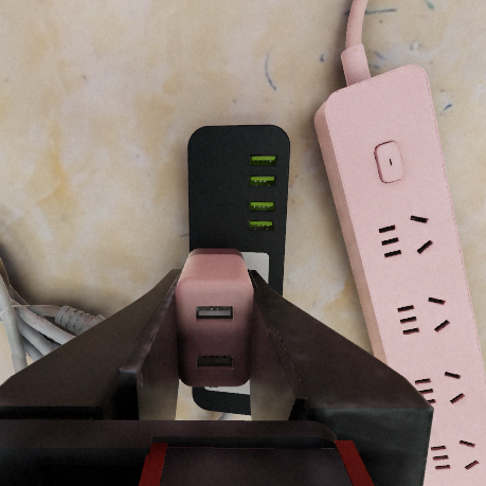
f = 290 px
Counting only the direction the gripper points, the bundled grey cable at (x=33, y=334) is ahead of the jaw tips by 4.3 cm.
The vertical component of the pink power strip at (x=393, y=113)'s offset from the gripper axis, in the wrist image, is 8.1 cm up.
Along the gripper's pointing direction, the pink power strip at (x=393, y=113) lies ahead of the fingertips by 1.7 cm.
Before approaching the bundled grey cable at (x=33, y=334), the arm must first move 11.4 cm left and 4.1 cm down.
Taken left-right from the claw, the pink power strip at (x=393, y=113) is located 7.9 cm right.
